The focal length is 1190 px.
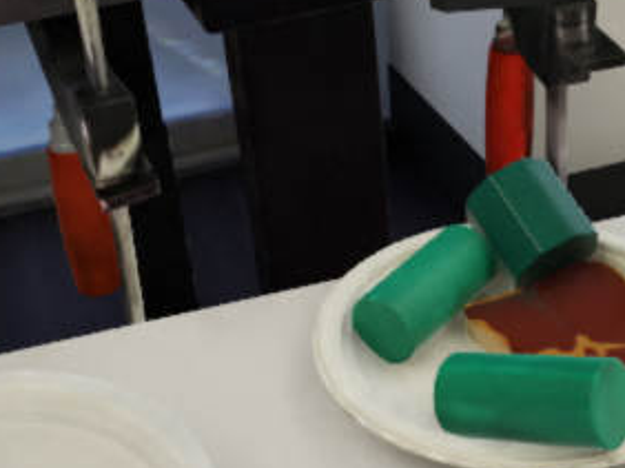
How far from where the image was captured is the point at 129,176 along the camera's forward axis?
17.91 inches

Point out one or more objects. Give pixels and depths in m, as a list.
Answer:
- faceted green block [539,240]: 0.452 m
- green cylinder [444,265]: 0.455 m

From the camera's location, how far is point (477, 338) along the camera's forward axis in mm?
454

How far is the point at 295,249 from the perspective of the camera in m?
0.619

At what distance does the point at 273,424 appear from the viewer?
17.00 inches

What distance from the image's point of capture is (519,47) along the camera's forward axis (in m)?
0.523

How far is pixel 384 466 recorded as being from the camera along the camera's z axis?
1.337 feet

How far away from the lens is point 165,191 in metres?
1.483

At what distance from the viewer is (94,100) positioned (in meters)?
0.434
